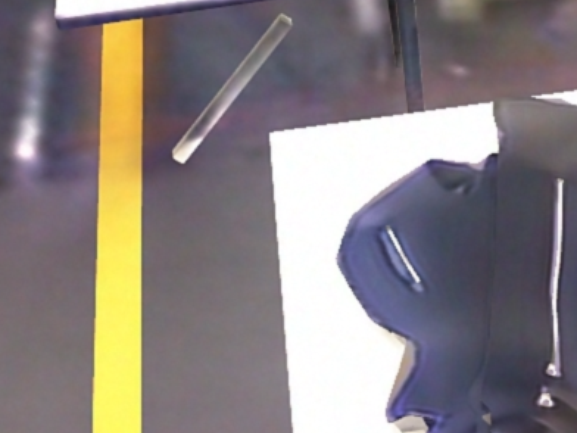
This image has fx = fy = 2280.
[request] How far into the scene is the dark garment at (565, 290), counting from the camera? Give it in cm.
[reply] About 235 cm.
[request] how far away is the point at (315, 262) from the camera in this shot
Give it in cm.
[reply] It's 246 cm away.
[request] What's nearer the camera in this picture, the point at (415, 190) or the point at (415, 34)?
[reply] The closer one is the point at (415, 190).
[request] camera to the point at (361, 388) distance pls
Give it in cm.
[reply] Roughly 232 cm from the viewpoint.
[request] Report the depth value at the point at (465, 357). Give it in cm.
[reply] The depth is 227 cm.
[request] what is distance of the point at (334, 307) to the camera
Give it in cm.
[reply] 241 cm from the camera.
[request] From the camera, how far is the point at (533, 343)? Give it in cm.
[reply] It's roughly 228 cm from the lens.
